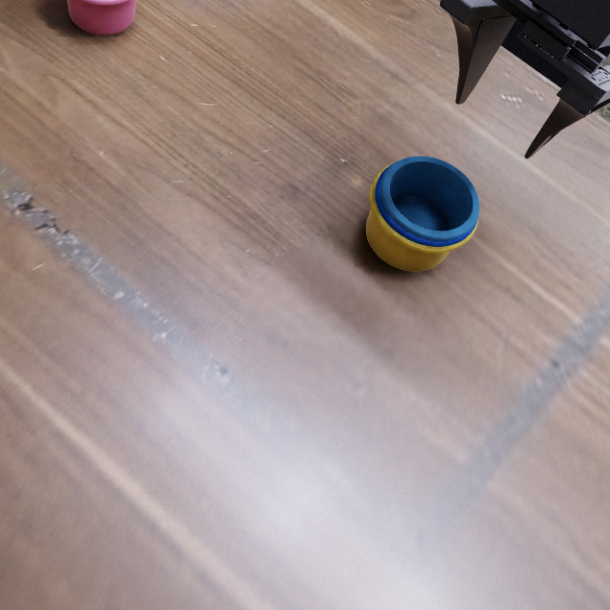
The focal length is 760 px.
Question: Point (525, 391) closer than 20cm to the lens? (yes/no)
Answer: No.

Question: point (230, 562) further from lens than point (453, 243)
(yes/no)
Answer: No.

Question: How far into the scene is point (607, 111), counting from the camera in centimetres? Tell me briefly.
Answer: Point (607, 111) is at a depth of 214.6cm.

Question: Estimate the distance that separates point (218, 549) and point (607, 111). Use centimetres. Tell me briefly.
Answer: The distance of point (218, 549) from point (607, 111) is about 199.6cm.

